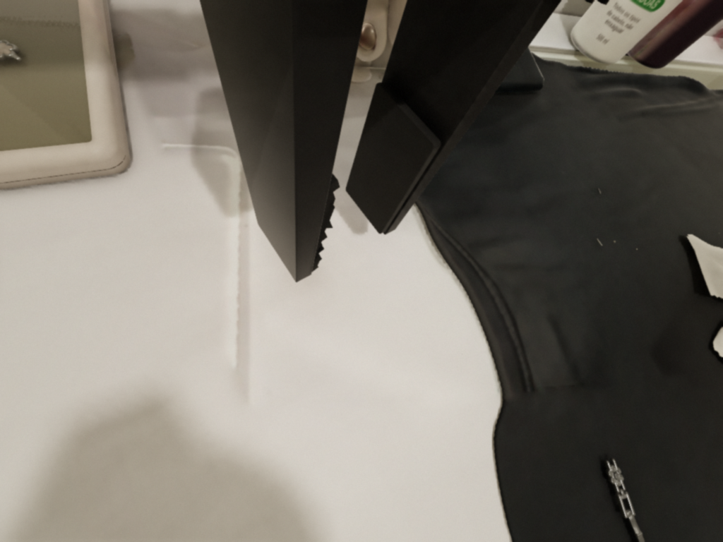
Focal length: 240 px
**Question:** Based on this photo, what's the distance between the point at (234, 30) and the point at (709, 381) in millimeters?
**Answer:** around 312 millimetres

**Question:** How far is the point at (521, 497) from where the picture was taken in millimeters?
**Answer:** around 120 millimetres

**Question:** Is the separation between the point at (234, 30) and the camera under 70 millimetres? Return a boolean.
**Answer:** true

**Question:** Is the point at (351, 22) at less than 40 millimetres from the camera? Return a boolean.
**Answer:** true

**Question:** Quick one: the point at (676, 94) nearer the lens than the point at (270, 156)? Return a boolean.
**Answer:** false

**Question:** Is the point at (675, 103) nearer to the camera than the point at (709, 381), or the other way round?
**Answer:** the point at (709, 381)

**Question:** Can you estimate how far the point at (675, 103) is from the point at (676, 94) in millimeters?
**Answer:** around 27 millimetres

